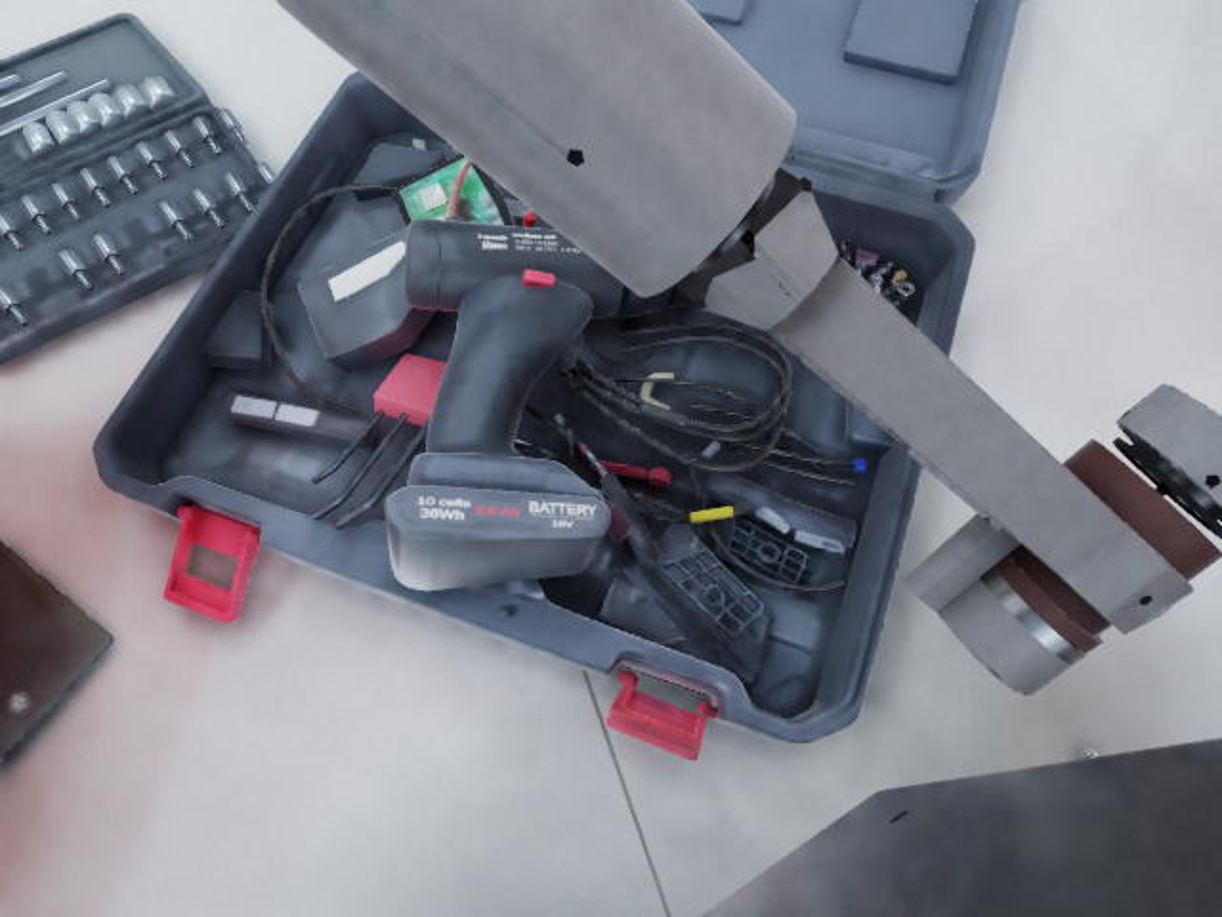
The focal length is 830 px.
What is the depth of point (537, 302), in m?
0.43
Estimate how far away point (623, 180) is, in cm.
16.3
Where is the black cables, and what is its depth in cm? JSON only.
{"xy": [785, 384], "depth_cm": 46.6}
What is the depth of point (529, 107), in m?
0.15
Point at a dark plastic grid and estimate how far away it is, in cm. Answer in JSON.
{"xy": [774, 560], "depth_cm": 43.4}
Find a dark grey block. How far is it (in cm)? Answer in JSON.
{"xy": [344, 321], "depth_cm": 47.7}
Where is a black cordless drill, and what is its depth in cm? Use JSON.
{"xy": [516, 297], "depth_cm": 43.3}
